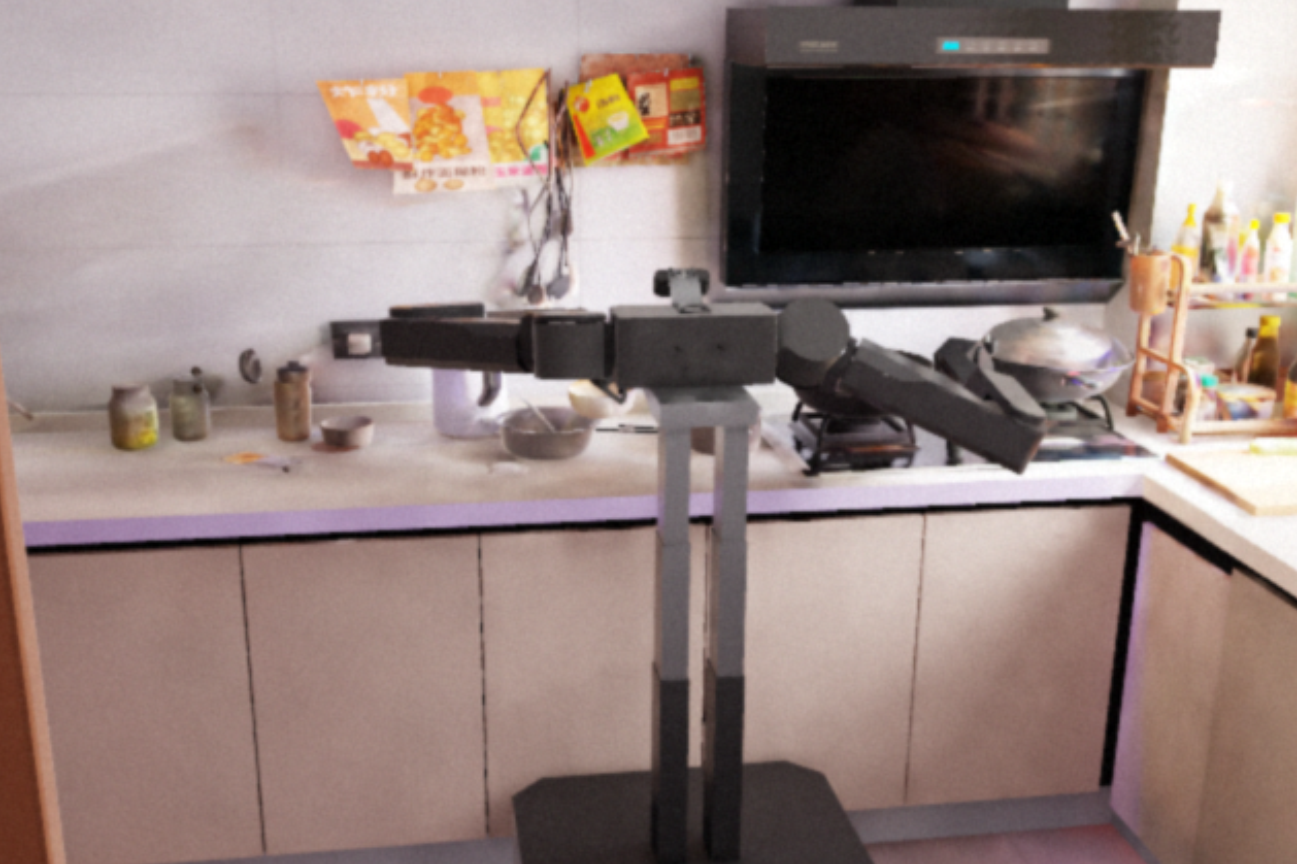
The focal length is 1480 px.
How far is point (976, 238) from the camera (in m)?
3.188
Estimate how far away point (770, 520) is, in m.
2.791
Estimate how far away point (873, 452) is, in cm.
295.5
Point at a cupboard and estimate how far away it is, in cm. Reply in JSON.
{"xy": [980, 667], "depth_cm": 294.6}
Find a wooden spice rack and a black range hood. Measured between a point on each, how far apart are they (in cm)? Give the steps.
Wooden spice rack: at (1240, 427), depth ≈ 304.7 cm
Black range hood: at (918, 7), depth ≈ 282.6 cm
Difference in the image plane ≈ 106.2 cm
Depth difference = 304.7 - 282.6 = 22.1 cm
Distance = √(difference in the image plane² + depth difference²) = √(106.2² + 22.1²) = 108.5 cm
